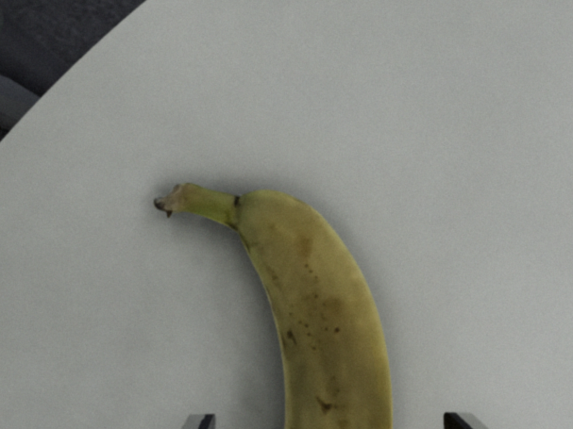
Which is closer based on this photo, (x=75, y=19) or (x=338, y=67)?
(x=338, y=67)

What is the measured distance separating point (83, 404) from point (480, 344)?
0.579 feet

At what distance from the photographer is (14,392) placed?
0.141m

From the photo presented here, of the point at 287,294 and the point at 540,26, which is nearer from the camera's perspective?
the point at 287,294

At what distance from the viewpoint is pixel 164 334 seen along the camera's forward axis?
0.143 meters

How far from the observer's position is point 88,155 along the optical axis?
0.151 metres

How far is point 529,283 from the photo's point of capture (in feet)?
0.479

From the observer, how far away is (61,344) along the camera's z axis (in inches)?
5.62

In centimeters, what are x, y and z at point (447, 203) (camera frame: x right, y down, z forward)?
(7.4, -0.5, 14.9)

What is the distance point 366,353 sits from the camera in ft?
0.355

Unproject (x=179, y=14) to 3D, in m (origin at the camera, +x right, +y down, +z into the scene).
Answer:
(-0.052, -0.097, 0.158)

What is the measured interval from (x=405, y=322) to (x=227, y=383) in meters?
0.083

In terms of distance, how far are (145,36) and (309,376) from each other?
167 millimetres

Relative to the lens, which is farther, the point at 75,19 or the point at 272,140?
the point at 75,19

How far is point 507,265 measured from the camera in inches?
5.77

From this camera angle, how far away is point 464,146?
0.152m

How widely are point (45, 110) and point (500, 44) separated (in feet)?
0.719
